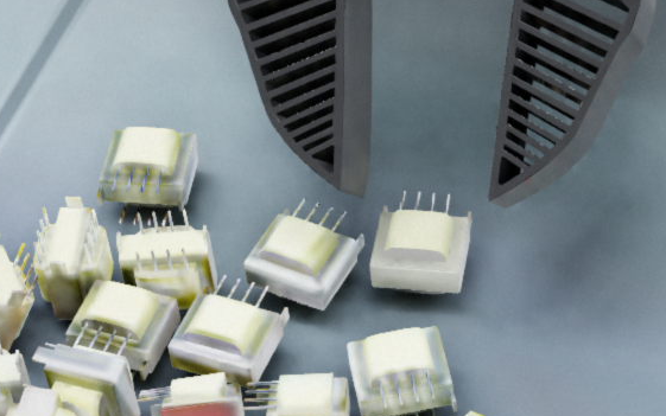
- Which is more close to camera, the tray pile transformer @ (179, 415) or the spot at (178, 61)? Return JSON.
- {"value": "tray pile transformer @ (179, 415)"}
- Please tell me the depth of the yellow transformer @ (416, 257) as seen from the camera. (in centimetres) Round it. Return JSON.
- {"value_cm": 48}
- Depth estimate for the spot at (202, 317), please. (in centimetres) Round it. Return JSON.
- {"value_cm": 48}
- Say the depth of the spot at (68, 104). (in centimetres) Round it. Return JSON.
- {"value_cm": 54}
